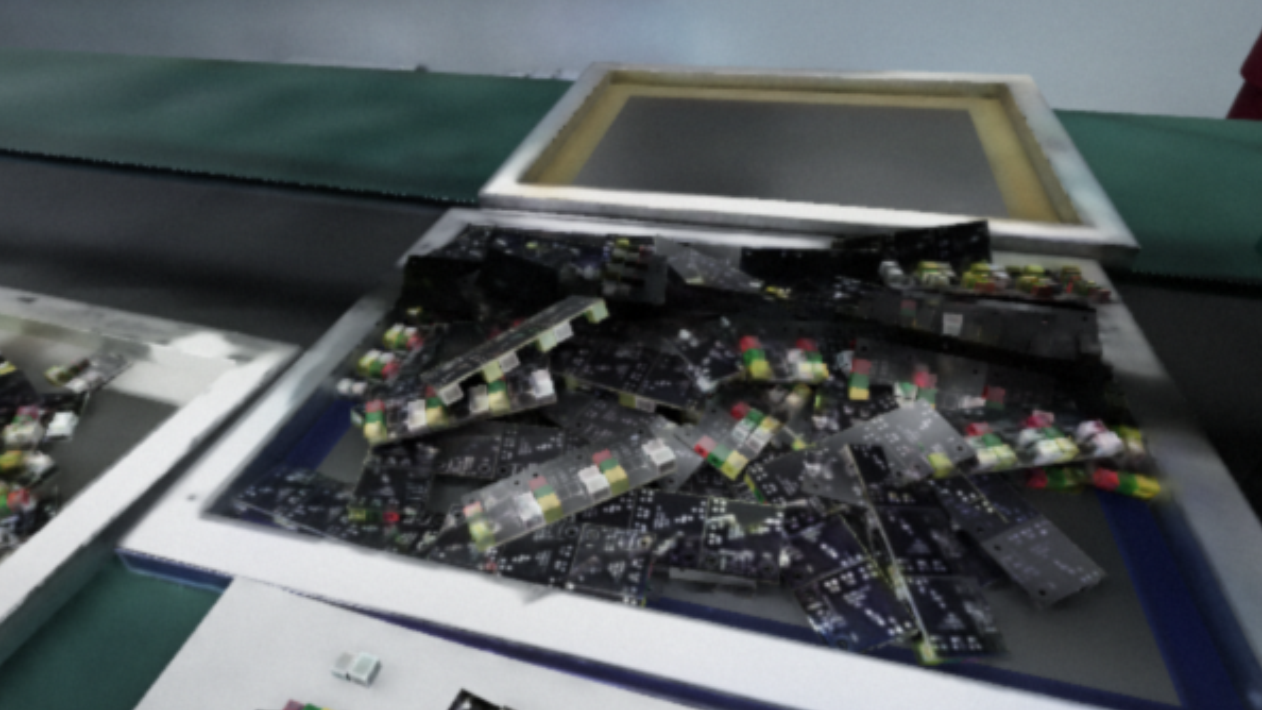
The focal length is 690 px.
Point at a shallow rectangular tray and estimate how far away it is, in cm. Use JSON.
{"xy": [651, 158], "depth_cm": 71.6}
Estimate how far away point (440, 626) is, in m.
0.299
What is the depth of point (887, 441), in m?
0.350
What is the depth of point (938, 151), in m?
0.697
